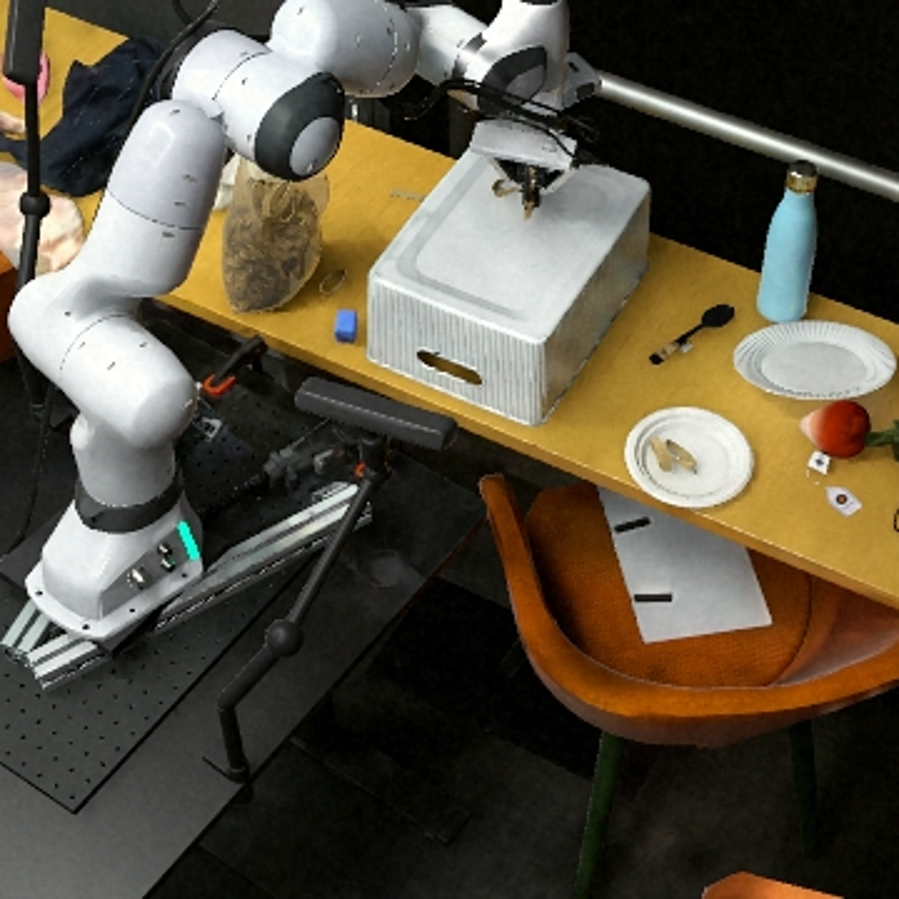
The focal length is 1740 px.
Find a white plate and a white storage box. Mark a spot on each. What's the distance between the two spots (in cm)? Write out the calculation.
White plate: pixel (850, 350), depth ≈ 247.7 cm
White storage box: pixel (523, 275), depth ≈ 235.4 cm
Gap in the image plane ≈ 47.4 cm
Depth gap = 247.7 - 235.4 = 12.3 cm
Distance = sqrt(gap in the image plane^2 + depth gap^2) = sqrt(47.4^2 + 12.3^2) = 49.0 cm
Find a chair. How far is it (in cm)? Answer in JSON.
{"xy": [805, 648], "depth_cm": 251.0}
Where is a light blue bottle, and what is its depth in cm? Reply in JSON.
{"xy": [787, 305], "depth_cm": 249.0}
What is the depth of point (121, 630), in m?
2.076
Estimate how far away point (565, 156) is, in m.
2.204
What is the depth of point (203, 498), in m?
2.275
